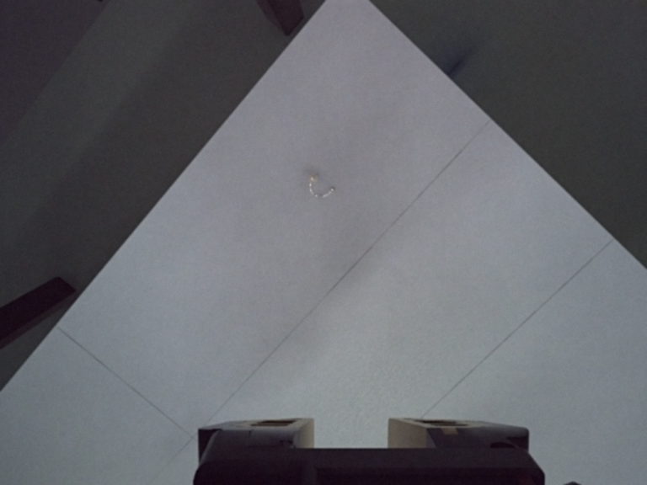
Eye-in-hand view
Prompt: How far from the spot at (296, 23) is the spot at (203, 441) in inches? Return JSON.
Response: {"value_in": 32.2}

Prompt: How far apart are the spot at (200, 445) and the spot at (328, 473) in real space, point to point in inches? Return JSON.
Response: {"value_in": 1.6}

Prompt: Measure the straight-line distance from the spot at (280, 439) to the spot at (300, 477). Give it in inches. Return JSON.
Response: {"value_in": 0.4}

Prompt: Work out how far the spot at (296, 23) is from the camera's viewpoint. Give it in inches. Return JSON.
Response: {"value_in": 33.3}

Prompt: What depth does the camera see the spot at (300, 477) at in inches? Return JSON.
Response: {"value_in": 4.3}

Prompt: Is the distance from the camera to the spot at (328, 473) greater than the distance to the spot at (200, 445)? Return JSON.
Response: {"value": false}

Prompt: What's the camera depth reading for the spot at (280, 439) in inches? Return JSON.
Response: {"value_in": 4.6}

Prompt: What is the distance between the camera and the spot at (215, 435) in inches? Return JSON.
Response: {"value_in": 4.8}

